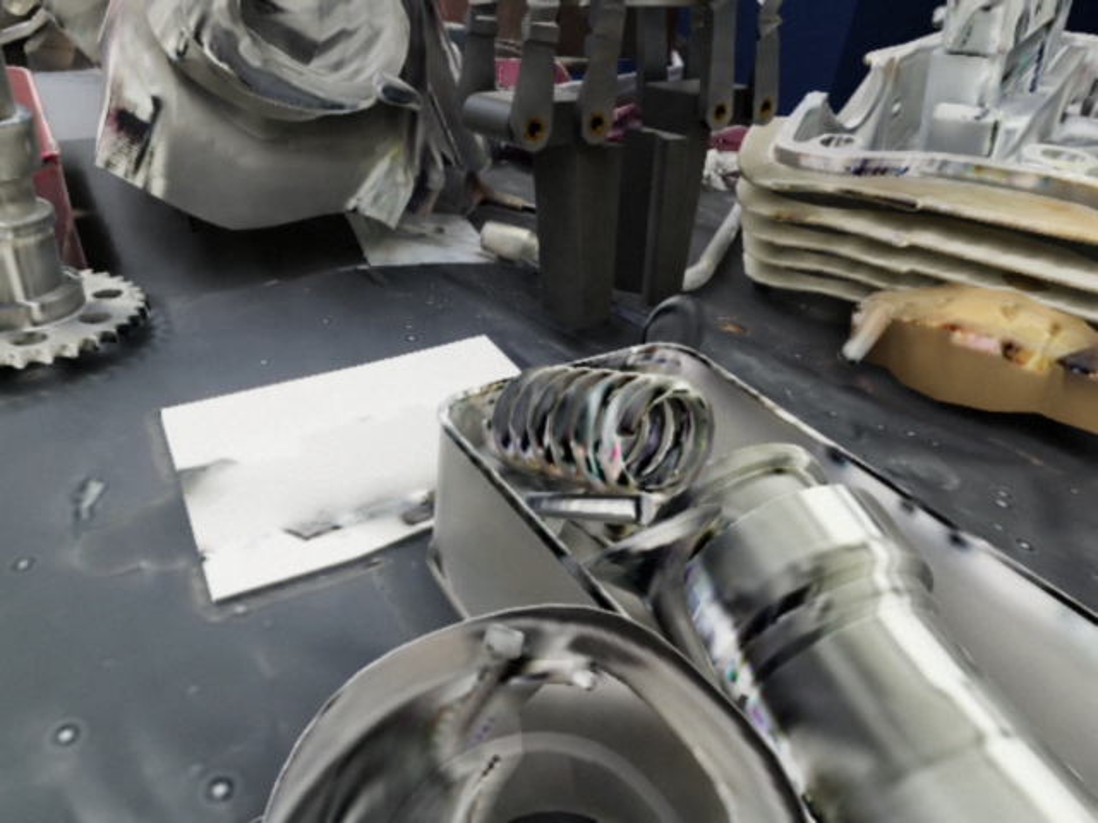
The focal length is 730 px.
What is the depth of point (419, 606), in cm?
14.6
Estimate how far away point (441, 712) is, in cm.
8.7
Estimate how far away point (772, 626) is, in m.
0.102
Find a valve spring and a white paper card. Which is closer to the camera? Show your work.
Valve spring: pixel (530, 446), depth ≈ 13.4 cm
White paper card: pixel (283, 456), depth ≈ 17.7 cm
Comparison: 13.4 < 17.7
Closer to the camera: valve spring
